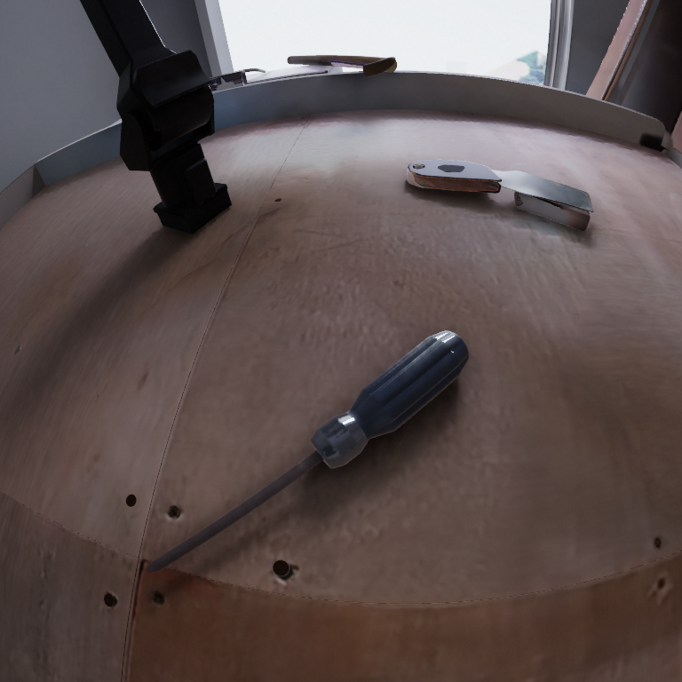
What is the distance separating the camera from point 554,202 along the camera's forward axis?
27.4 centimetres

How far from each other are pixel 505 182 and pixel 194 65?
31.0 cm

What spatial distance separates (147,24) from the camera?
0.185 m

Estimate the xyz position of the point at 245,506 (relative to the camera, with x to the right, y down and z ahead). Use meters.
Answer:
(-0.044, 0.077, 0.147)

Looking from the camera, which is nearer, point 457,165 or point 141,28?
point 141,28

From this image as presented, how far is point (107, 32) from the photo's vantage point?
0.170 meters

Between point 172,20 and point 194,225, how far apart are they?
123.9cm

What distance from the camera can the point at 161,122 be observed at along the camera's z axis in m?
0.222

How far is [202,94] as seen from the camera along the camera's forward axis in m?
0.240

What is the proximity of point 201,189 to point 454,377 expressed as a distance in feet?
0.937

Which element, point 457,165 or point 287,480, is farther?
point 457,165

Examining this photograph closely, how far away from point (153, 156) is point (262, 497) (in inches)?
12.04

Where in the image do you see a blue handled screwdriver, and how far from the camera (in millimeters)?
(391, 400), 165 millimeters

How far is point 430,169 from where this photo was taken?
0.327 m

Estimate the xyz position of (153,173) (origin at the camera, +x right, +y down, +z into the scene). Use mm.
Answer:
(-183, -163, 281)

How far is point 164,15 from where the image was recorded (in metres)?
0.765

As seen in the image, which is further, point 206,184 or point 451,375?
point 206,184

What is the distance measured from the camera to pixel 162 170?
10.88 inches
